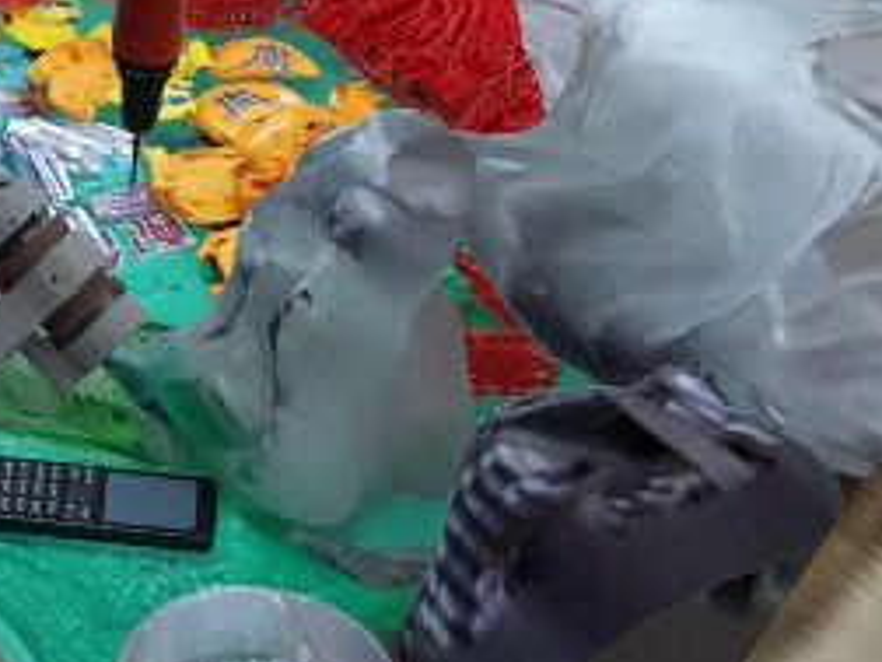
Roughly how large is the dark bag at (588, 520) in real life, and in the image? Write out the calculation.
Actual size ≈ 23.0 cm
Endpoints: (395, 644), (752, 417)
Size in pixels = √((752 − 395)² + (644 − 417)²) = 423 px
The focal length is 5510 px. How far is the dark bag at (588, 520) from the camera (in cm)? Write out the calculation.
Depth = focal length × actual size ÷ size in pixels = 5510 × 23.0 ÷ 423 = 299.6 cm
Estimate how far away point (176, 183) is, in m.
3.222
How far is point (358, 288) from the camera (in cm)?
293.0
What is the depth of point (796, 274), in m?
2.827
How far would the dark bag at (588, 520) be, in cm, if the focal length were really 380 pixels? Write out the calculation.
Depth = focal length × actual size ÷ size in pixels = 380 × 23.0 ÷ 423 = 20.7 cm
